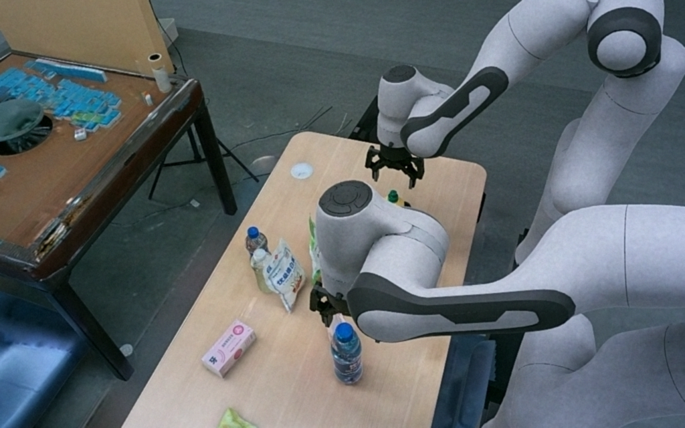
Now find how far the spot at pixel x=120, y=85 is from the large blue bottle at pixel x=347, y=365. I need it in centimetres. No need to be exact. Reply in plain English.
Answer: The estimated distance from the spot at pixel x=120, y=85 to the large blue bottle at pixel x=347, y=365 is 153cm.
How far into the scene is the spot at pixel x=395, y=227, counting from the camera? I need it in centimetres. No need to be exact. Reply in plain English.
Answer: The spot at pixel x=395, y=227 lies at roughly 67cm from the camera.
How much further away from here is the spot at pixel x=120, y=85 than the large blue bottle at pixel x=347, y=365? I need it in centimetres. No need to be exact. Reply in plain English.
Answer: How much farther the spot at pixel x=120, y=85 is than the large blue bottle at pixel x=347, y=365 from the camera: 89cm.
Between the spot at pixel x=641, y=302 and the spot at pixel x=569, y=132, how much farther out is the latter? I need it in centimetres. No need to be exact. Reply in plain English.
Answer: The spot at pixel x=569, y=132 is farther from the camera than the spot at pixel x=641, y=302 by 59cm.
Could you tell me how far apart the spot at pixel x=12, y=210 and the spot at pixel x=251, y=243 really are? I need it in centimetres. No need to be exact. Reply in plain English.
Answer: The vector from the spot at pixel x=12, y=210 to the spot at pixel x=251, y=243 has a length of 85cm.
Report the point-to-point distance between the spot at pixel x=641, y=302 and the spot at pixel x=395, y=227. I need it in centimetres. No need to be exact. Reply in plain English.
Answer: The real-world distance between the spot at pixel x=641, y=302 and the spot at pixel x=395, y=227 is approximately 28cm.
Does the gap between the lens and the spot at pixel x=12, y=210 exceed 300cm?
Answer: Nope
